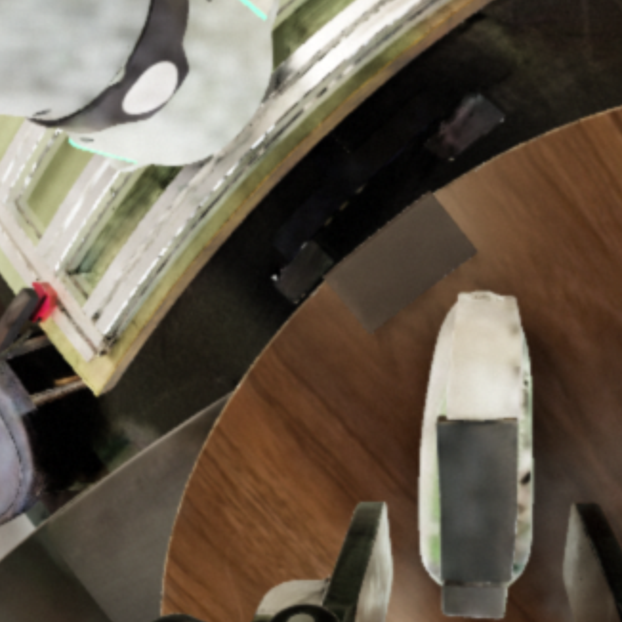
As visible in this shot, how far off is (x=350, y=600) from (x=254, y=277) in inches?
51.48

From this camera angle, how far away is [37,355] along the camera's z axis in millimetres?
1646

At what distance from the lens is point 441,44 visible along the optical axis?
45.45 inches

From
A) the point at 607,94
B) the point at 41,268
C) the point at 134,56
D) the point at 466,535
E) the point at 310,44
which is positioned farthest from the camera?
the point at 607,94

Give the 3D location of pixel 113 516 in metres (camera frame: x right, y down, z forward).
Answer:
(-0.489, 0.442, 1.118)

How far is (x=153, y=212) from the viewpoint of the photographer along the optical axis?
44.3 centimetres

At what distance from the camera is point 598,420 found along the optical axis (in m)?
0.17

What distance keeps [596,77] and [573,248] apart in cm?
118.9

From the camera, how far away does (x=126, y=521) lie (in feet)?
3.63

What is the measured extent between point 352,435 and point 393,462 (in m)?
0.02

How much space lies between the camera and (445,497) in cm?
12.2

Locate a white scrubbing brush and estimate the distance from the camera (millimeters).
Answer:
[493,460], 116 millimeters

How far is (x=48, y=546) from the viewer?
3.916 feet

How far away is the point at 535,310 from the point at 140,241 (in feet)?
1.21

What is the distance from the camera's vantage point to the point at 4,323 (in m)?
0.47

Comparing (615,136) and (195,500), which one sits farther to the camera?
(195,500)

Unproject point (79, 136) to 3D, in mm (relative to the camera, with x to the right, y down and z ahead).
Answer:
(-165, -125, 333)

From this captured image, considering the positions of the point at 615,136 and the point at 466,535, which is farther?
the point at 615,136
